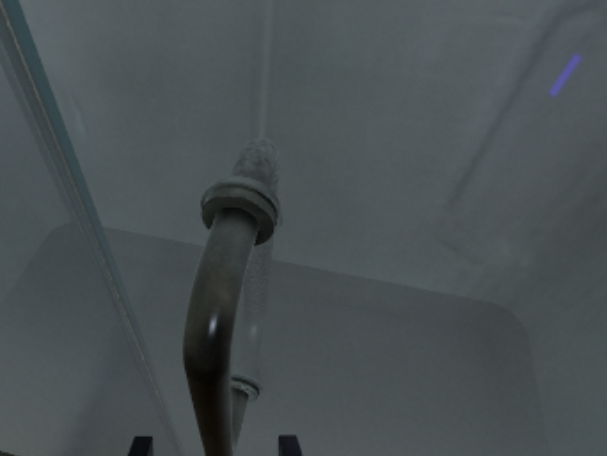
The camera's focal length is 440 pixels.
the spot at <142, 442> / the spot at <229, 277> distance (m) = 0.072
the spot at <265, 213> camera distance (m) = 0.176
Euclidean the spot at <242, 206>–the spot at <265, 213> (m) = 0.010
